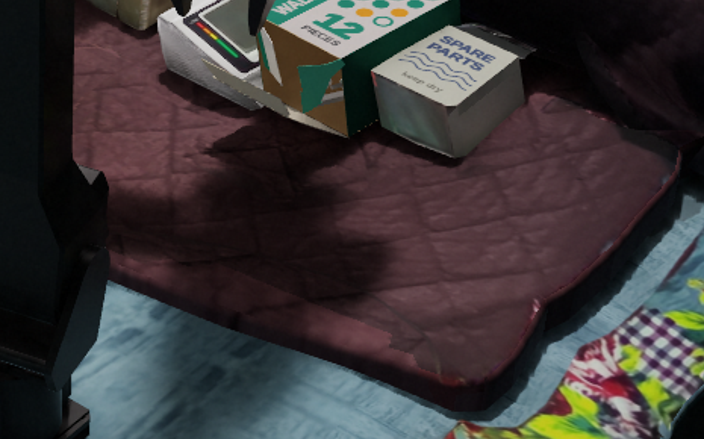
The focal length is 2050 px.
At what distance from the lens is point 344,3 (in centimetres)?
136.6

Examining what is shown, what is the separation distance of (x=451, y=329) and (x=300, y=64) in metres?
0.28

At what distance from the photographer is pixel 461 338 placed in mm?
1187

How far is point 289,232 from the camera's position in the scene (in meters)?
1.28

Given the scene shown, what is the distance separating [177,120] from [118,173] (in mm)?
71

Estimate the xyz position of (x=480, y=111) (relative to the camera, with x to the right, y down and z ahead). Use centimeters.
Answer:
(8.4, -7.1, 133.7)

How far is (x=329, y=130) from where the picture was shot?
1330 mm

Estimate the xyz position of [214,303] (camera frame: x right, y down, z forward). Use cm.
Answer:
(-8.2, 5.0, 122.3)

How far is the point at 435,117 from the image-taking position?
1.32 meters

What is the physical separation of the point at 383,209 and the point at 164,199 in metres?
0.14

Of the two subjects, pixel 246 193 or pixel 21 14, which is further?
pixel 246 193

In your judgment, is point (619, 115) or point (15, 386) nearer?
point (15, 386)

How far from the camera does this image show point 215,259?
1.25 metres

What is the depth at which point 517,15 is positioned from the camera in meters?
1.38

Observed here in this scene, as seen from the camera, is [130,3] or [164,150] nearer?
[164,150]

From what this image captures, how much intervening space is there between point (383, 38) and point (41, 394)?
38.7cm

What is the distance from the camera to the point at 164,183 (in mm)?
1318
